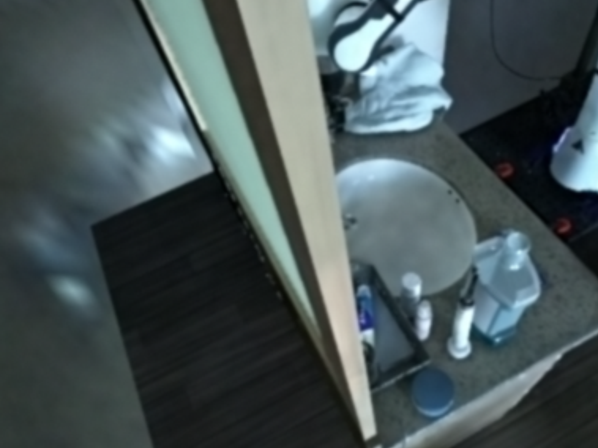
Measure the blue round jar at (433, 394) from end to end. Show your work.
Physical size ≈ 8.1 cm
Endpoints: (433, 369), (433, 416)
Size in pixels = 416 − 369 = 47 px
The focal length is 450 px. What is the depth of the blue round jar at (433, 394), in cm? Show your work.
Distance from the camera = focal length × physical size / size in pixels = 450 × 8.1 / 47 = 77.6 cm
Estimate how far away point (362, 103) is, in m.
1.18
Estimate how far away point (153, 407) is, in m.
1.84
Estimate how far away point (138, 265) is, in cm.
219.4
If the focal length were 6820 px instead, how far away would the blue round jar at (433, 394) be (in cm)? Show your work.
Distance from the camera = focal length × physical size / size in pixels = 6820 × 8.1 / 47 = 1175.4 cm
